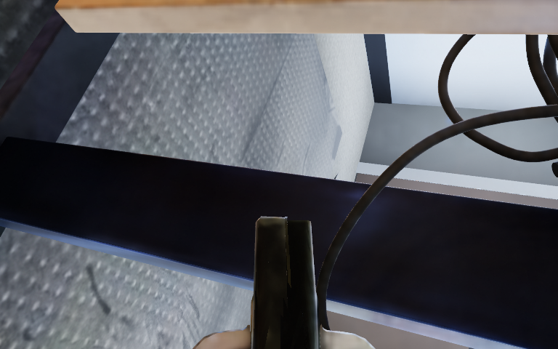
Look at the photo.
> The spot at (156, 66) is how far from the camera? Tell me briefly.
Roughly 748 mm from the viewpoint.
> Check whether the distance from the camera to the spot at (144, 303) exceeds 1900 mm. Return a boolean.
False
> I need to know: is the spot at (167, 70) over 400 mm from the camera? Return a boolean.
True
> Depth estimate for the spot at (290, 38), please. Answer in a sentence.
I'd say 1258 mm.
